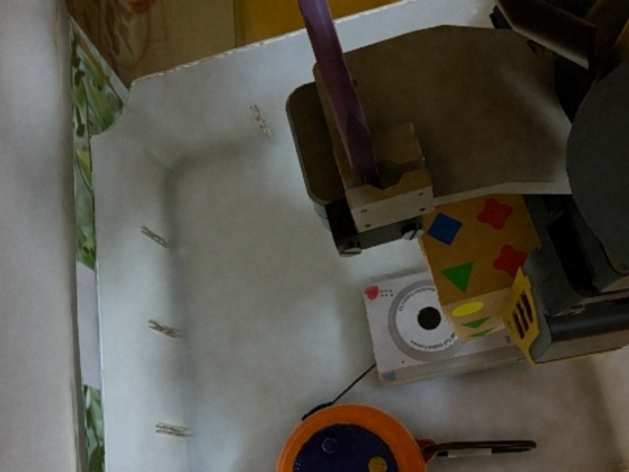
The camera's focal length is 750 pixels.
Q1. Could you figure out which of the surface at (332,333) and the surface at (189,41) is farther away?
A1. the surface at (189,41)

Q2. Could you figure out which of the surface at (433,0) and the surface at (219,237) is farther away?
A2. the surface at (219,237)

Q3. Could you figure out which of the surface at (342,358) and the surface at (193,161) is farther away?
A3. the surface at (193,161)

Q4. How far are the surface at (189,41) and the surface at (332,333) from each other (centimeters)?
A4. around 24.8 cm

Q5. What's the 3D distance the surface at (433,0) to the surface at (342,358) (centimeters)?
A5. around 20.7 cm

